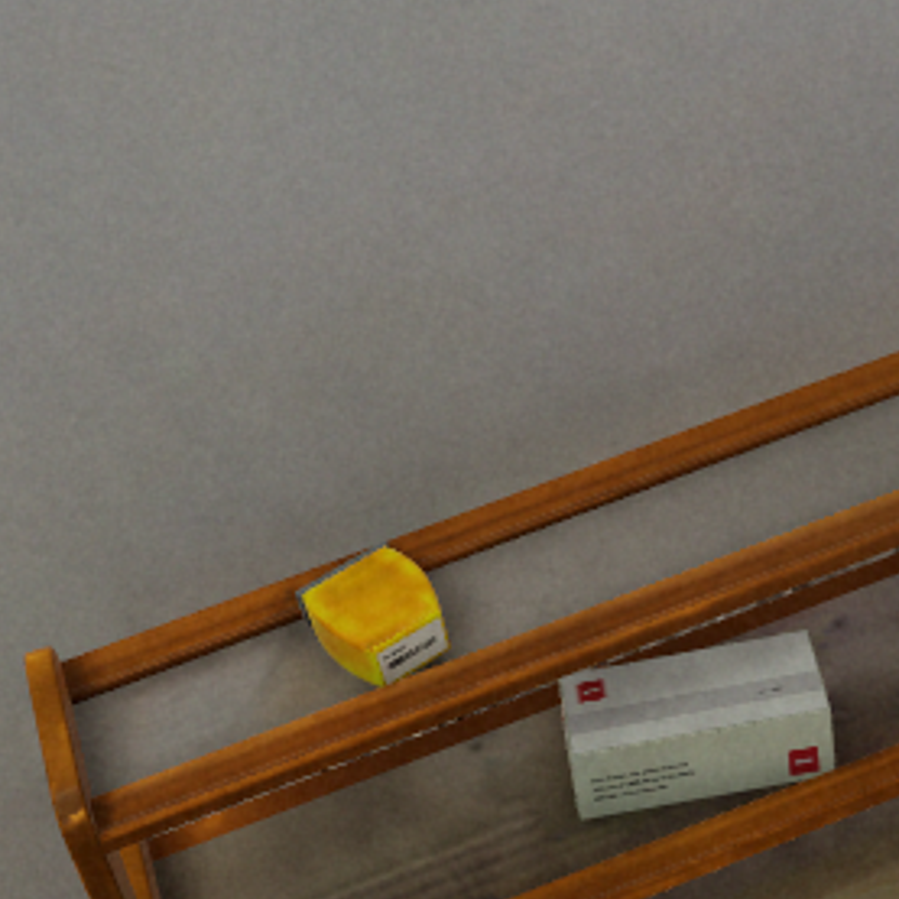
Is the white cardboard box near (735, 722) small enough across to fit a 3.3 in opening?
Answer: Yes
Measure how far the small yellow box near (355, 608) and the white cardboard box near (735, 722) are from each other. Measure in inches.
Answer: Approx. 7.2 in
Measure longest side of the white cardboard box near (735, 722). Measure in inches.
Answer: Approx. 4.4 in
